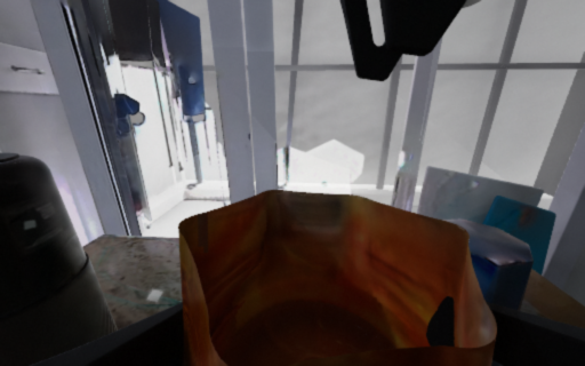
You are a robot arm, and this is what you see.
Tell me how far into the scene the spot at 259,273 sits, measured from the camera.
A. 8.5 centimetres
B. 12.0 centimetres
A
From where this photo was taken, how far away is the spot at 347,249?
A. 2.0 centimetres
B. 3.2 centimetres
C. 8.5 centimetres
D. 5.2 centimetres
C
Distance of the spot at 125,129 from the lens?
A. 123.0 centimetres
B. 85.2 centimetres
A
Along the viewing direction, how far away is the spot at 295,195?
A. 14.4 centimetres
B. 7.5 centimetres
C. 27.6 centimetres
B
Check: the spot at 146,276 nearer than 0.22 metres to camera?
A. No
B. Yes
A
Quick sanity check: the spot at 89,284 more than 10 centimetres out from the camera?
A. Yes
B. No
A
